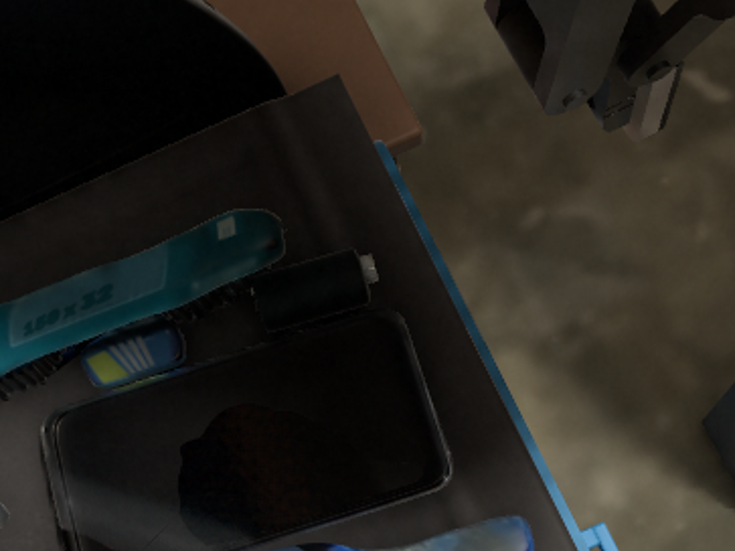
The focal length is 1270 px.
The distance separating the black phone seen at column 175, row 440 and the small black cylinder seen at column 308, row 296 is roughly 0.087 meters.
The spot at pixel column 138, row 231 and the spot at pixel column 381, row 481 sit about 0.170 meters from each other.
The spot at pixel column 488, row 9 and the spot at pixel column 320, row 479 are 0.344 meters apart.
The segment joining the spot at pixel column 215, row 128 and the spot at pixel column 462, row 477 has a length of 0.207 meters.
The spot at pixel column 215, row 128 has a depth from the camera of 0.621 meters.
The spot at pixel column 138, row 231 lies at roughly 0.608 meters from the camera.
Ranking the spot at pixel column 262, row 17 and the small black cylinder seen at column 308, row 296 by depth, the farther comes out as the spot at pixel column 262, row 17.
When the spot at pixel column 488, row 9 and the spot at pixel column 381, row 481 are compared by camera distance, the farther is the spot at pixel column 381, row 481.
